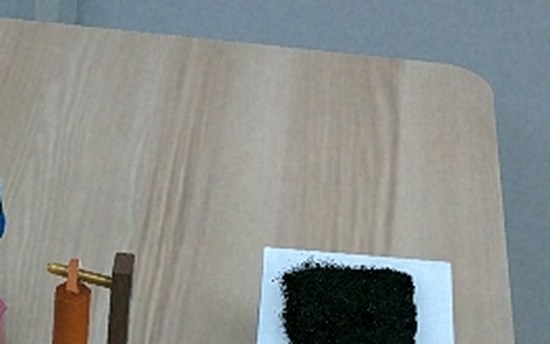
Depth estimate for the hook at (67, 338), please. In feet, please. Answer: 3.6 feet
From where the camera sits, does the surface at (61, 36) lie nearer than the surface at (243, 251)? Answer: no
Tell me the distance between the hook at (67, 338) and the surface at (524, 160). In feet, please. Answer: 2.7 feet
